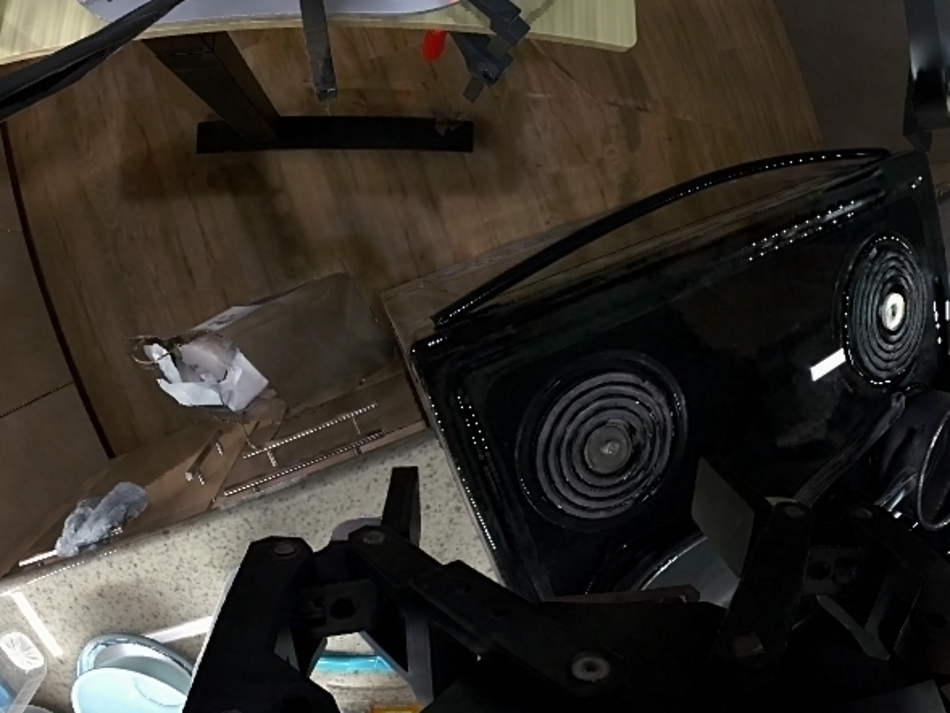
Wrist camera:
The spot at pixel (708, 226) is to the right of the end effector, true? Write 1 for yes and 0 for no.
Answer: 1
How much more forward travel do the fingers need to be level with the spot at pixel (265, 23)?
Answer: Around 29.0 centimeters to go.
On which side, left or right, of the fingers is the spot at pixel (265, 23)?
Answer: Easy: left.
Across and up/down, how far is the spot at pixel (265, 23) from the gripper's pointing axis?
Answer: Shift 19.7 centimeters left and 26.1 centimeters up.
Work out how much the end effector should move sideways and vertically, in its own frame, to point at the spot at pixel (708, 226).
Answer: The sideways and vertical offset from the gripper's axis to the spot at pixel (708, 226) is 22.2 centimeters right and 8.3 centimeters up.
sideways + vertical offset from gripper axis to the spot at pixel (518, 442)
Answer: Move the gripper 2.4 centimeters right and 11.8 centimeters down.
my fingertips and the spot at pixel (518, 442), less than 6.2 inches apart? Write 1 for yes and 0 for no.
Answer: 0
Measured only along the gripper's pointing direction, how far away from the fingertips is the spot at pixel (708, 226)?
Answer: It's 36.3 centimeters.
